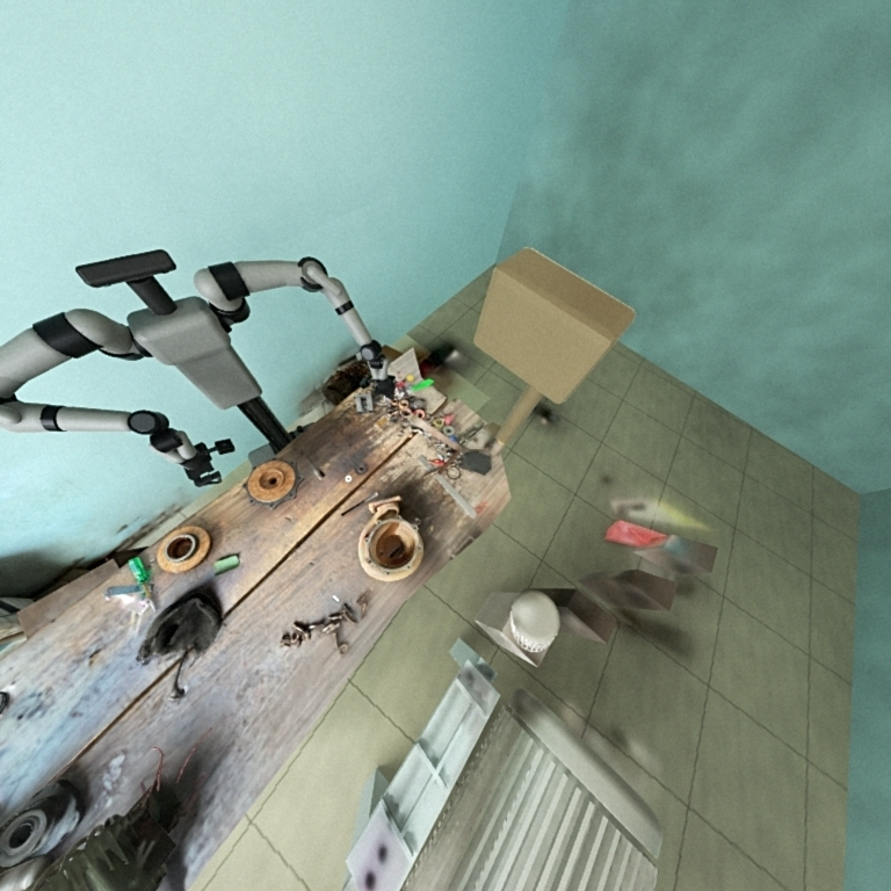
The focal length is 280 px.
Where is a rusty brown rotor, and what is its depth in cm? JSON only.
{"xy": [181, 562], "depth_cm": 88.8}
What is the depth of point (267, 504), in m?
0.970
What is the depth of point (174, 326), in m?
0.776
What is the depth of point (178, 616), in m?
0.846
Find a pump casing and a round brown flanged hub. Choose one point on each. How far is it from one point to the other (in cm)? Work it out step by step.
Pump casing: pixel (377, 548), depth ≈ 97.4 cm
Round brown flanged hub: pixel (275, 491), depth ≈ 97.9 cm
Difference in the image plane ≈ 40.7 cm
Depth difference = 97.9 - 97.4 = 0.5 cm
Total distance = sqrt(difference in the image plane^2 + depth difference^2) = sqrt(40.7^2 + 0.5^2) = 40.7 cm
